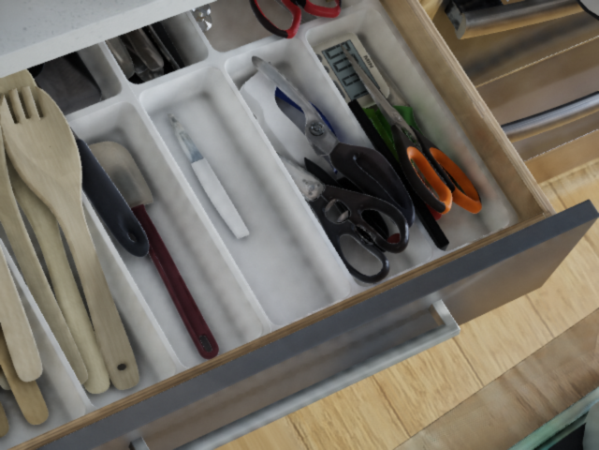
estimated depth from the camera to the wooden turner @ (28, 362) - 1.71 meters
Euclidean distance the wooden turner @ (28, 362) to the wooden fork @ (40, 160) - 0.19 meters
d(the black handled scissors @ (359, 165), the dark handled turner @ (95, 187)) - 0.25 meters
